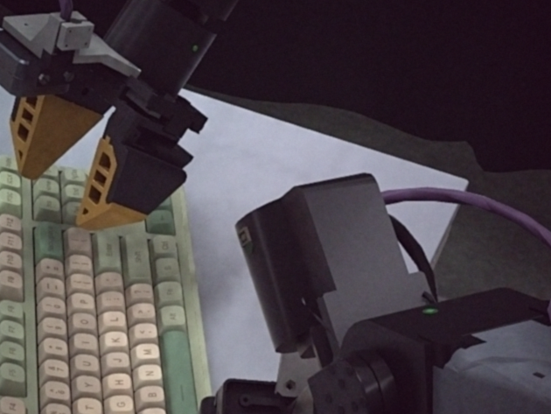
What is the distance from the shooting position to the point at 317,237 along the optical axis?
2.581 feet

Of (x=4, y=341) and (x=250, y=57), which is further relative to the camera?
(x=250, y=57)

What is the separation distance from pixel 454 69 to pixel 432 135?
0.100m

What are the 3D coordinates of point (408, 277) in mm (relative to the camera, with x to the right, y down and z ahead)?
(56, 29, 796)

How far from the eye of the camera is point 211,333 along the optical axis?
123.1 centimetres

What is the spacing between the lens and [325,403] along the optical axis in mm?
744

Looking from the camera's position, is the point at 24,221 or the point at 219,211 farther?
the point at 219,211

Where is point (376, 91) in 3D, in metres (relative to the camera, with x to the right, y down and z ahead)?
(0.118, -0.135, 2.224)

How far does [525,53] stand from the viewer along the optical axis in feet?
6.977

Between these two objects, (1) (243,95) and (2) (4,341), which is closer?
(2) (4,341)

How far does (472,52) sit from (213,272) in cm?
96.5

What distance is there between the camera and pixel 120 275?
1.213 m

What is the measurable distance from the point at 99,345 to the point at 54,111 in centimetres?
14.8

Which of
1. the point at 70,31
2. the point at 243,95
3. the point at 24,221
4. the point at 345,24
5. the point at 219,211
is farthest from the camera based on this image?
the point at 243,95

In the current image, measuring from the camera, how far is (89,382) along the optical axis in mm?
1128

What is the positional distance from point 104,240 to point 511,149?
1.048m

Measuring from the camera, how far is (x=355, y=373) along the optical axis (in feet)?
2.360

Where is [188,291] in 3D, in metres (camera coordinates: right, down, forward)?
(-0.056, 0.055, 1.226)

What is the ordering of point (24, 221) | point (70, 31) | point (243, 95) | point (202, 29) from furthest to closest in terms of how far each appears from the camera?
1. point (243, 95)
2. point (24, 221)
3. point (202, 29)
4. point (70, 31)

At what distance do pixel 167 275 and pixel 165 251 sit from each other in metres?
0.024

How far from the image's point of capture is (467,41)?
85.97 inches

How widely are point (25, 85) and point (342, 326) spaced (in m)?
0.383

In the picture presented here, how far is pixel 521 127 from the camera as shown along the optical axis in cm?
219.4
